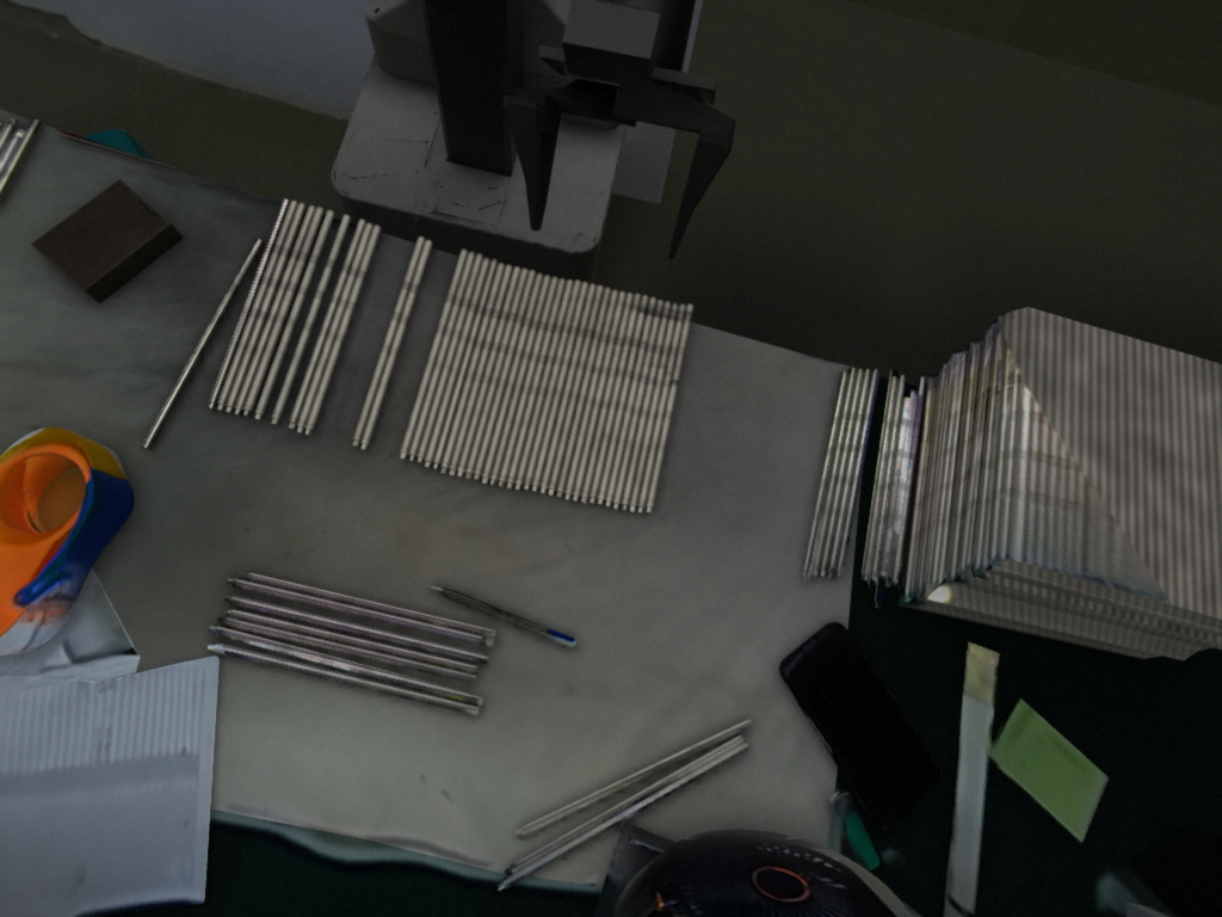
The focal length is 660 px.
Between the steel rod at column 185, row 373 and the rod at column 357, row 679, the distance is 32 cm.
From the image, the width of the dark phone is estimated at 8 cm.
